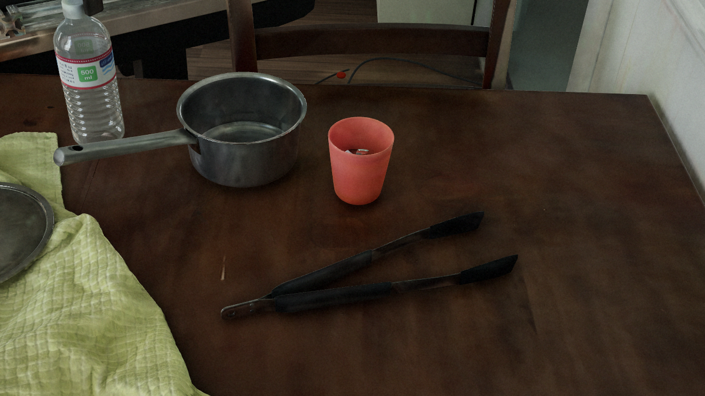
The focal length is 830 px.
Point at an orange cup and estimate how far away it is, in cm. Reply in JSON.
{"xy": [352, 177], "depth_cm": 95.1}
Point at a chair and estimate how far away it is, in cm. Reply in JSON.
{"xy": [319, 43], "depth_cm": 121.8}
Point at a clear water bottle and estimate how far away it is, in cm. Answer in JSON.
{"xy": [95, 55], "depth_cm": 95.8}
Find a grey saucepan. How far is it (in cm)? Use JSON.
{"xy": [243, 139], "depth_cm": 106.8}
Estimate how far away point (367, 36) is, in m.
1.222
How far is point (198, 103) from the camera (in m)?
1.036
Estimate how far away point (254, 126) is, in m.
1.089
